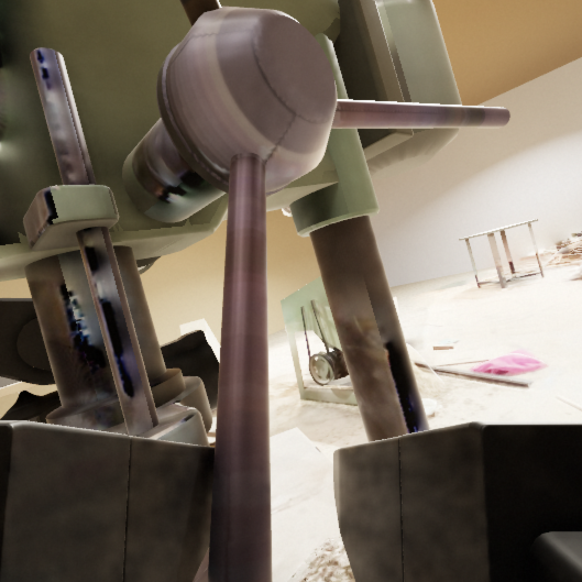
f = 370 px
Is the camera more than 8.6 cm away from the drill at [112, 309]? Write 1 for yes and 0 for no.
1
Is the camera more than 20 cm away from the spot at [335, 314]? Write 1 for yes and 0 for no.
1
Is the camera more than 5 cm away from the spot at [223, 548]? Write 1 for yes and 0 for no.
1
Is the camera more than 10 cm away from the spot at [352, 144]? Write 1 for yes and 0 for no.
1
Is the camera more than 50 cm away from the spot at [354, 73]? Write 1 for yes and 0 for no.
0
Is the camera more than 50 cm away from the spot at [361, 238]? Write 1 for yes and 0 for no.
0
